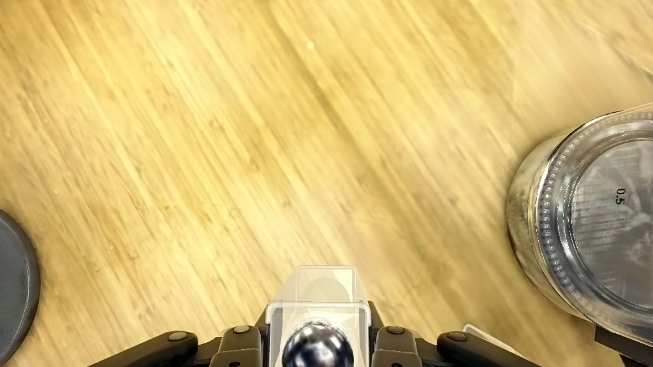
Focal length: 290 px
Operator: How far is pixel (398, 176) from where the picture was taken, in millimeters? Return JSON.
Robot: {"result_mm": 235}
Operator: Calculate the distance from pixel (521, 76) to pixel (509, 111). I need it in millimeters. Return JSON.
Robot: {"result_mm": 34}
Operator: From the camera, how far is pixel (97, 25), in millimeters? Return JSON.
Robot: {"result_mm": 245}
